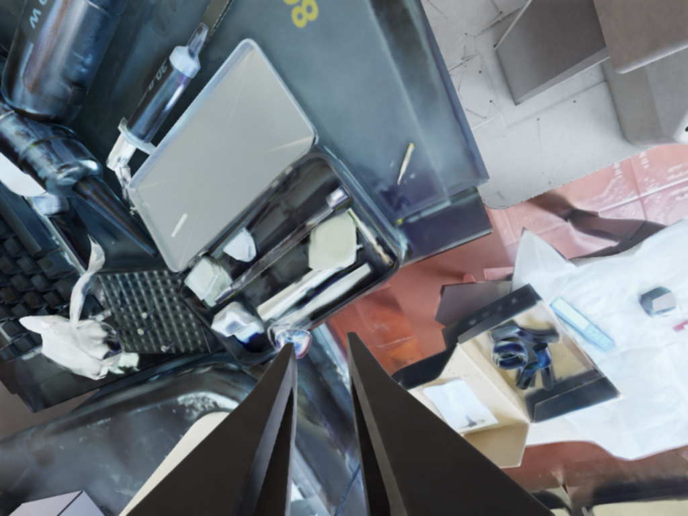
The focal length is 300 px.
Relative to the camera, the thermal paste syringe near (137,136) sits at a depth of 0.229 m.
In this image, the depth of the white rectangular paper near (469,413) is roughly 0.585 m.
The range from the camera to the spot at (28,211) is 0.273 m.
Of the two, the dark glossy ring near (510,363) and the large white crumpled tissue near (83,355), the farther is the dark glossy ring.
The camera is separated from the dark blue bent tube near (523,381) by 0.549 m.
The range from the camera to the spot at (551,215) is 0.878 m.
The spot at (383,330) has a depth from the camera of 1.106 m.
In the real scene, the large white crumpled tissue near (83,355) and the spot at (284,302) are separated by 0.221 m, point to point.
